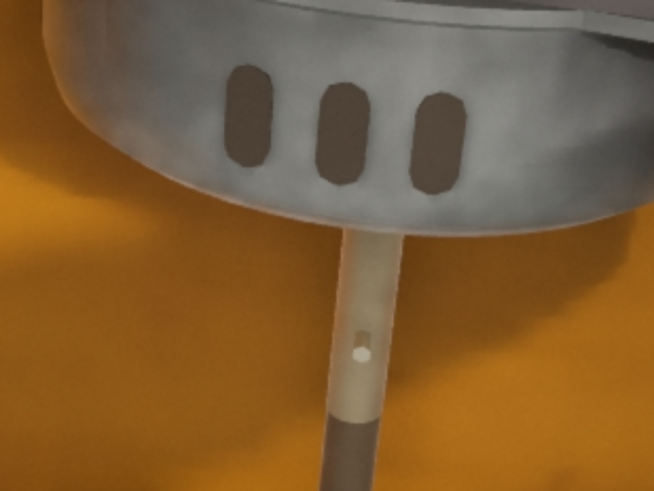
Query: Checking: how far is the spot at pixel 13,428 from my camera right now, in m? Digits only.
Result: 0.240
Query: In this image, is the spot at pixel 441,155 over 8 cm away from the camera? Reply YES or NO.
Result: YES
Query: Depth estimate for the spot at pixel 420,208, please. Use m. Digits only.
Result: 0.130
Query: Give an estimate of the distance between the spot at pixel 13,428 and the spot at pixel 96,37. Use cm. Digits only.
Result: 11.9
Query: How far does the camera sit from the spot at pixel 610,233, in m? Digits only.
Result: 0.218
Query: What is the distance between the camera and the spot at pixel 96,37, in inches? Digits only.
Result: 5.4
